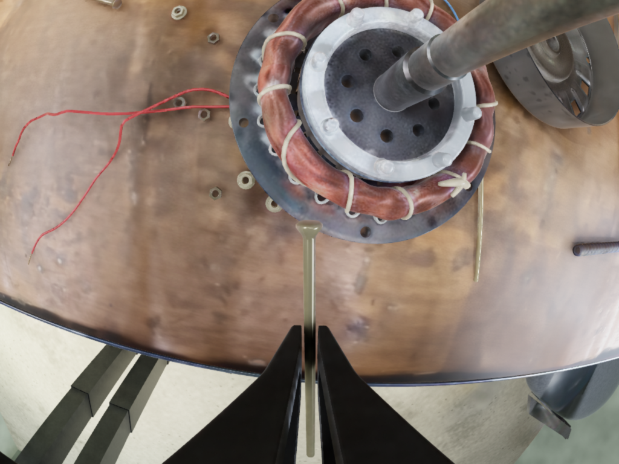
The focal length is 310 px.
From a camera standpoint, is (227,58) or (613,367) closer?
(227,58)

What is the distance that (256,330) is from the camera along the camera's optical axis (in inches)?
8.00

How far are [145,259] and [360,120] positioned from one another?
6.35 inches

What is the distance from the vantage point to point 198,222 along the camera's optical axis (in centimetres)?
18.5

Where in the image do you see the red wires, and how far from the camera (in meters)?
[54, 113], 0.129 meters

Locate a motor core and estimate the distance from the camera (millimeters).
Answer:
[414, 103], 98 millimeters

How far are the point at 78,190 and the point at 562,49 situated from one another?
388 millimetres

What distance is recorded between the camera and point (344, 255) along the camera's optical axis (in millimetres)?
196

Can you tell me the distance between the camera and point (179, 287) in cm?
19.3

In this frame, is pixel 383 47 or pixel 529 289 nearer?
pixel 383 47

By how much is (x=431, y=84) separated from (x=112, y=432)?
0.634m

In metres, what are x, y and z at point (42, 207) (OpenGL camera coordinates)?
(-0.204, 0.019, -0.171)

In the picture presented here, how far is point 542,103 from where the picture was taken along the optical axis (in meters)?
0.151

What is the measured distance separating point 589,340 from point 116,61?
532 mm

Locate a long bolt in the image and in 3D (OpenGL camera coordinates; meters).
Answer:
(304, 226), at (-0.001, 0.001, -0.089)

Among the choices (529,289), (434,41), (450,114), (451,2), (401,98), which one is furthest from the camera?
(529,289)

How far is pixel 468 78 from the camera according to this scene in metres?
0.107

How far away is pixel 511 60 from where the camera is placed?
147 millimetres

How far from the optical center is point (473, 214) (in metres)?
0.197

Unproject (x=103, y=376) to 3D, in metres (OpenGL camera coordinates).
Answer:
(-0.444, -0.311, -0.506)
